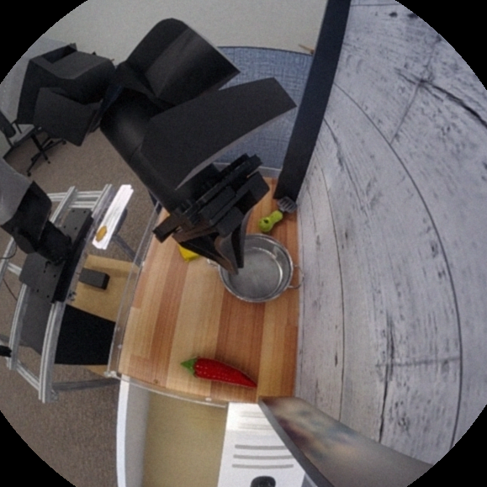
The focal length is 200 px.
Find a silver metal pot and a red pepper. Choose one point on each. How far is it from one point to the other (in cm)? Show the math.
Silver metal pot: at (271, 282), depth ≈ 28.3 cm
Red pepper: at (204, 370), depth ≈ 20.1 cm
Difference across the image ≈ 12.7 cm
Depth difference = 28.3 − 20.1 = 8.2 cm
Total distance = √(difference across the image² + depth difference²) = √(12.7² + 8.2²) = 15.1 cm
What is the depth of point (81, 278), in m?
0.59
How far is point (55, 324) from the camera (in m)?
0.23
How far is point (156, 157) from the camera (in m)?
0.07
